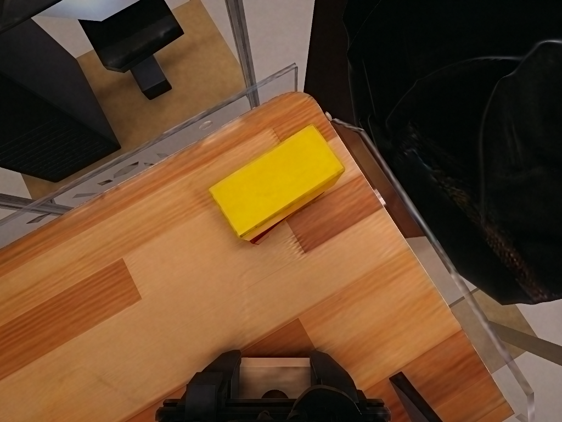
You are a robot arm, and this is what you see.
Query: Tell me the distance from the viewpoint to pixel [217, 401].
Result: 112 mm
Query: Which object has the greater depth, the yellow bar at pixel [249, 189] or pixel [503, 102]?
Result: pixel [503, 102]
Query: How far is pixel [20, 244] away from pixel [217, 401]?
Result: 177 mm
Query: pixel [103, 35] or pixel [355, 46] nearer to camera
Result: pixel [103, 35]
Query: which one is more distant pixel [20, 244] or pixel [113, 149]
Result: pixel [113, 149]
